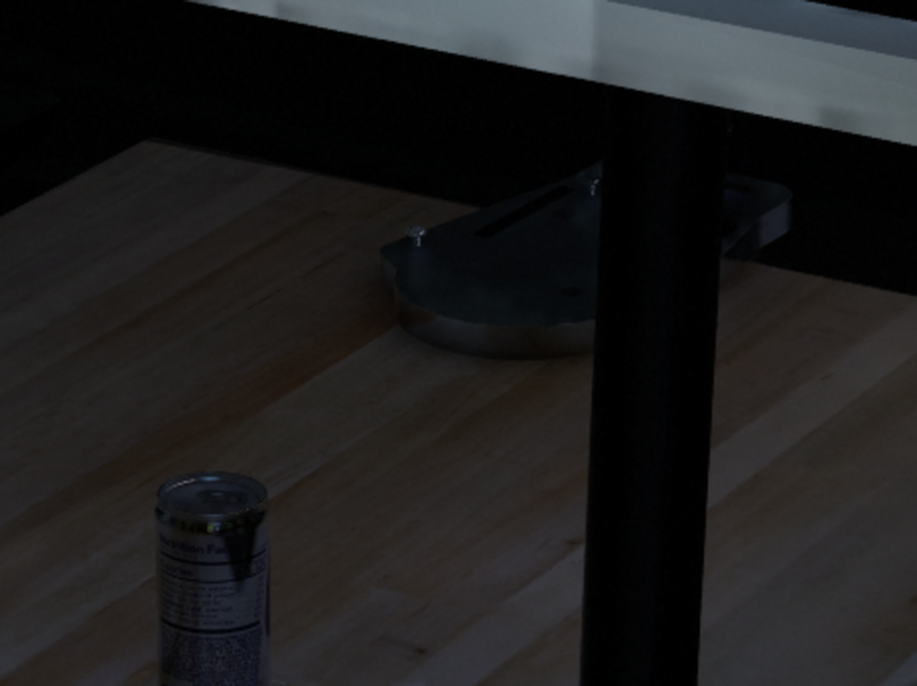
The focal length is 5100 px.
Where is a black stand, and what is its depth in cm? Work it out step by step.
Position in the image: (645, 608)
Opposite edges: (582, 609), (699, 615)
Size in the image = sqrt((699 - 582)**2 + (615 - 609)**2) = 117 px
Actual size ~ 3.5 cm
Distance = focal length * actual size / size in the image = 5100 * 3.5 / 117 = 152.6 cm
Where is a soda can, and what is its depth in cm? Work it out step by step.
Position in the image: (215, 541)
Opposite edges: (156, 625), (269, 624)
Size in the image = sqrt((269 - 156)**2 + (625 - 624)**2) = 113 px
Actual size ~ 5.2 cm
Distance = focal length * actual size / size in the image = 5100 * 5.2 / 113 = 234.7 cm
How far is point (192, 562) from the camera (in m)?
2.314
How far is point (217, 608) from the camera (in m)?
2.322
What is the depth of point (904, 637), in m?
2.504
